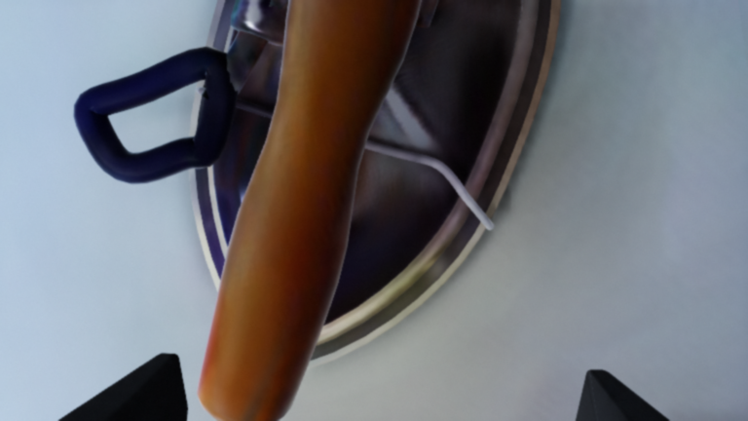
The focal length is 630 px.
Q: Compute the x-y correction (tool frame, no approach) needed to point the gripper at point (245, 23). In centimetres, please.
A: 4.7 to the left and 3.3 up
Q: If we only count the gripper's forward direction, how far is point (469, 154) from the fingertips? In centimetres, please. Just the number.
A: 13.9
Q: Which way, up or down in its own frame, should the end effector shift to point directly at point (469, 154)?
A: down
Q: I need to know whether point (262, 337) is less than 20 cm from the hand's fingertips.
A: yes
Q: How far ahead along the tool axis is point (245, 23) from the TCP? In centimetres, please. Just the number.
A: 12.2
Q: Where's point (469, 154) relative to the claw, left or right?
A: right
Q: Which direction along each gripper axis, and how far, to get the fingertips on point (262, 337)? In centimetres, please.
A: 3.2 to the left, 3.1 down and 4.9 forward
